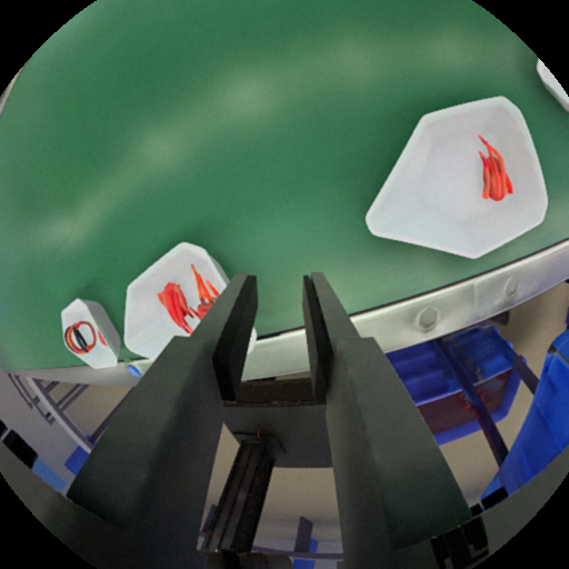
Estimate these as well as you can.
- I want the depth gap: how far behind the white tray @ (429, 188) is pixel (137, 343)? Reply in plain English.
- It's 6.6 centimetres deeper.
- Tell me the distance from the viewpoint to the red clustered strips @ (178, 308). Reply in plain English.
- Its depth is about 16.4 centimetres.
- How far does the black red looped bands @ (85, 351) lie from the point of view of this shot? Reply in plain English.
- I'd say 20.0 centimetres.
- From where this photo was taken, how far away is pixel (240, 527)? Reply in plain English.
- Roughly 43.3 centimetres.
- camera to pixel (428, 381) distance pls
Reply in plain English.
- Somewhere near 72.8 centimetres.
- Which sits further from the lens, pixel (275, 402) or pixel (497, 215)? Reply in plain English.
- pixel (275, 402)
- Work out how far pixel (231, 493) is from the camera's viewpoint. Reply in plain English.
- That's 57.7 centimetres.
